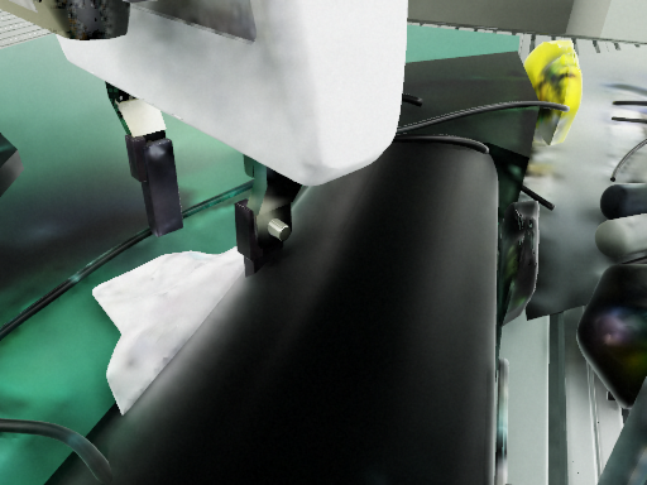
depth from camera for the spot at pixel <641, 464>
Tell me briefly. 3.2in or so.
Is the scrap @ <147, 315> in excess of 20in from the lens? no
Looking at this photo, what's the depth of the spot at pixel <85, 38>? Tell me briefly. Looks like 5.9in.
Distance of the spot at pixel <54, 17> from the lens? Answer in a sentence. The camera is 5.8in from the spot at pixel <54, 17>.
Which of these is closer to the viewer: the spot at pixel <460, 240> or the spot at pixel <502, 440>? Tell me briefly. The spot at pixel <502, 440>, by the look of it.
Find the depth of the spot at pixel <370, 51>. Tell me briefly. Roughly 5.9in from the viewpoint.
